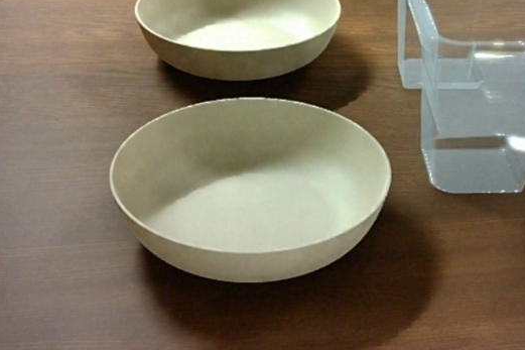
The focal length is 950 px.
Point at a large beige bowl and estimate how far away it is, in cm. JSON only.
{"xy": [217, 203], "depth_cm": 72.1}
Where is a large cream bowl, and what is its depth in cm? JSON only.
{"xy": [242, 15], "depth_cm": 101.7}
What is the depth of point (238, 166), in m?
0.763
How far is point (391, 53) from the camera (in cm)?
96.3
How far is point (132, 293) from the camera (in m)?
0.638
